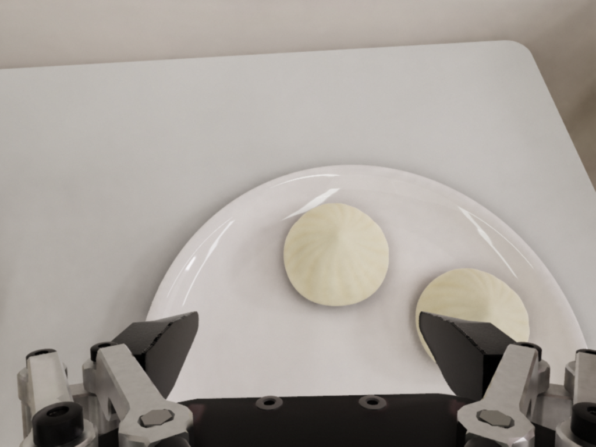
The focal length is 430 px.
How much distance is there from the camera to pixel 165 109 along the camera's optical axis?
43.2 cm

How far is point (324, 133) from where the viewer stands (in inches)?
16.50

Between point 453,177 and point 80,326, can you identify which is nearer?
point 80,326

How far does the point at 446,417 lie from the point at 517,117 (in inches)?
16.68

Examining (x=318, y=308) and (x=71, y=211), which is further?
(x=71, y=211)

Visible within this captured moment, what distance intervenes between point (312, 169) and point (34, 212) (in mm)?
247

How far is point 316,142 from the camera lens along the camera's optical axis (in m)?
0.41

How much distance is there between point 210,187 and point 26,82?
0.775 feet

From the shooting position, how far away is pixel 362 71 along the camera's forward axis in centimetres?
45.5

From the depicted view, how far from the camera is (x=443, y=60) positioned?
1.516 ft

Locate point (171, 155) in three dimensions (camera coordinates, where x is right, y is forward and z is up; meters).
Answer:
(-0.119, 0.407, 0.064)

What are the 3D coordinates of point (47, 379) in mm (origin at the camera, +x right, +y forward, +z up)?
(-46, 79, -29)

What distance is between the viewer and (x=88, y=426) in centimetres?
6.4

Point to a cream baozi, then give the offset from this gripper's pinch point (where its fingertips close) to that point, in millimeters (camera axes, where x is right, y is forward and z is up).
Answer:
(331, 254), offset (20, 129, 16)

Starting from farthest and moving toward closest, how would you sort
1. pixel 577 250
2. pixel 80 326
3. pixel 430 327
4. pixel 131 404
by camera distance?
pixel 577 250 > pixel 80 326 > pixel 430 327 > pixel 131 404

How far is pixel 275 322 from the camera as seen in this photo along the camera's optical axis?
33.2cm

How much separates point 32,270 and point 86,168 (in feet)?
0.34

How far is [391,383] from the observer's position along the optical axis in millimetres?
313
